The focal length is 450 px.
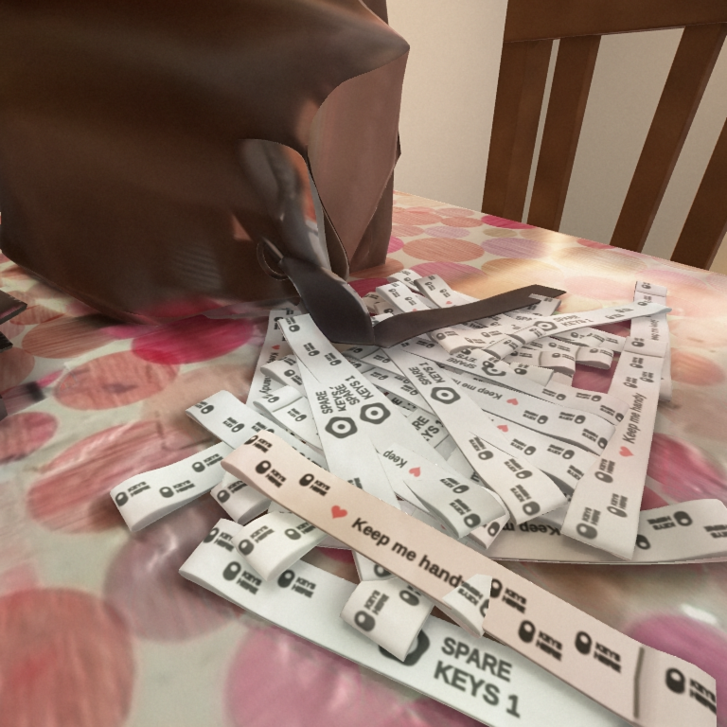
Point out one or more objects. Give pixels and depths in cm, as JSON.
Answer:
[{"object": "white printed strap", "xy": [598, 670], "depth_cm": 10.9}, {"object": "wooden chair", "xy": [521, 68], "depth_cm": 50.2}]

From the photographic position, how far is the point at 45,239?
0.854 ft

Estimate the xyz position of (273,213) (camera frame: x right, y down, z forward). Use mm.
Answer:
(-46, -76, 231)

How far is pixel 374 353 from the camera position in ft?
0.77

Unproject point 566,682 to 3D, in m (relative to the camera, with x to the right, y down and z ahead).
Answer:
(0.048, 0.075, 0.107)

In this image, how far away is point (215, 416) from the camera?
196 millimetres

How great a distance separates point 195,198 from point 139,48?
64 mm

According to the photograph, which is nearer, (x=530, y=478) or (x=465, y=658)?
(x=465, y=658)

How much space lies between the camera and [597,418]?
179 millimetres

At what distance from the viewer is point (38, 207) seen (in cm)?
24.9

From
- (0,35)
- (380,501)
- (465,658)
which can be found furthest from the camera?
(0,35)

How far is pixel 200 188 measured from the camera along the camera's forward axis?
22.7 cm

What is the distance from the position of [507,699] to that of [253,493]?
9.3cm

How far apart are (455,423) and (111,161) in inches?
8.22

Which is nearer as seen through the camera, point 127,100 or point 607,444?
point 607,444

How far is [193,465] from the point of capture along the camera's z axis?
173mm

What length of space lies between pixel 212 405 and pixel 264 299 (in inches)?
3.79

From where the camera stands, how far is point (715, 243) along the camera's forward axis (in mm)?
402
